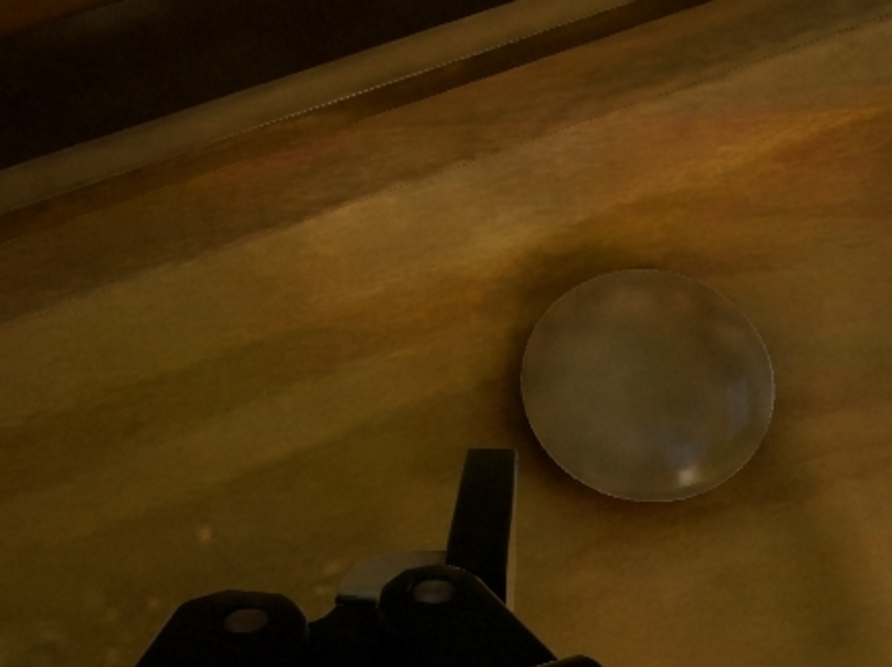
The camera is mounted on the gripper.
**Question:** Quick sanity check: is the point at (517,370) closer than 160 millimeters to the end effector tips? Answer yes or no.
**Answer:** yes

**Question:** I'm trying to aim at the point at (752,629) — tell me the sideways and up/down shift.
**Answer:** 7 millimeters to the right and 39 millimeters down

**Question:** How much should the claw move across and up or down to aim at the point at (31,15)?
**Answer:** 145 millimeters to the left and 63 millimeters up

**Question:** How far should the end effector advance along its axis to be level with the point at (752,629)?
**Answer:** ~25 millimeters

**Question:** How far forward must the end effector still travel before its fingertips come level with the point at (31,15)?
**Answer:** ~105 millimeters

